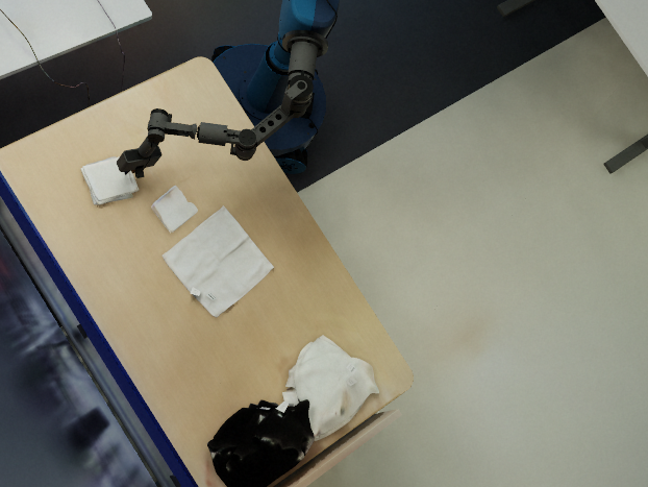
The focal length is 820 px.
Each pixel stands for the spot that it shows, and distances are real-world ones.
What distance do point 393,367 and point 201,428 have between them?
753mm

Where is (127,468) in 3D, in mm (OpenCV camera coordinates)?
(-647, 741, 2726)

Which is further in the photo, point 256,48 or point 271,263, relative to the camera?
point 256,48

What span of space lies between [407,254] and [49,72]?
189.8cm

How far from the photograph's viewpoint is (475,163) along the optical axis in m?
4.288

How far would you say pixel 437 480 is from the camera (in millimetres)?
3797

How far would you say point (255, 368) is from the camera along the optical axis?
9.799ft

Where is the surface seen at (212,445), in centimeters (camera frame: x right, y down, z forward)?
(-38.5, 69.5, 283.9)

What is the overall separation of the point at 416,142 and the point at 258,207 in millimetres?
1353

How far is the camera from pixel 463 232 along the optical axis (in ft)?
13.661

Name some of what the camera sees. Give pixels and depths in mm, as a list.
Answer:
- white towel [221,252]: 3057 mm
- black towel [276,434]: 2799 mm
- folded towel [177,204]: 3059 mm

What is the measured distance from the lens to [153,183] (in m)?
3.061

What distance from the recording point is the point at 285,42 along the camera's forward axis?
2.931 metres

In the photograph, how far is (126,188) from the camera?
3001mm

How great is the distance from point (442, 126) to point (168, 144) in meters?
1.705

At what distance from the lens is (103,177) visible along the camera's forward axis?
2987mm

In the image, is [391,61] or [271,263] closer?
[271,263]

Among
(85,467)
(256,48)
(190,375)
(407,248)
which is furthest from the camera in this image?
(407,248)
